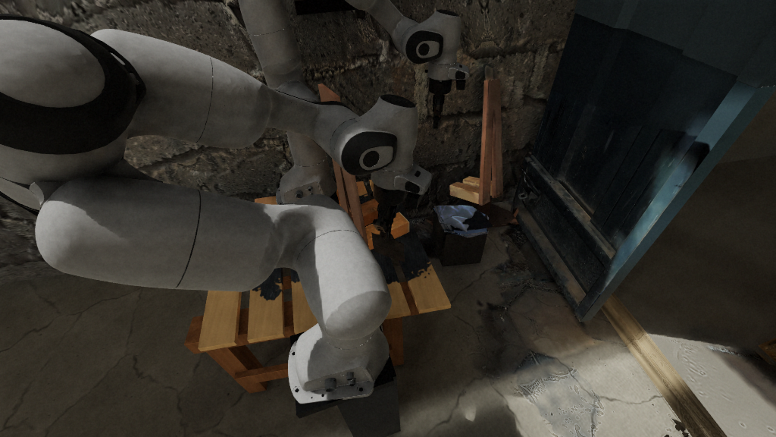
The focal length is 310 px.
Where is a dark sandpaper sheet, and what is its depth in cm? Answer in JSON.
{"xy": [383, 245], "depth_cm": 81.5}
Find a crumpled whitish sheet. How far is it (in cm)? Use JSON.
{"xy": [458, 211], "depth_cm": 133.9}
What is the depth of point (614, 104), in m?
0.924
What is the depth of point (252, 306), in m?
0.844
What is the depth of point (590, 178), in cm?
106.1
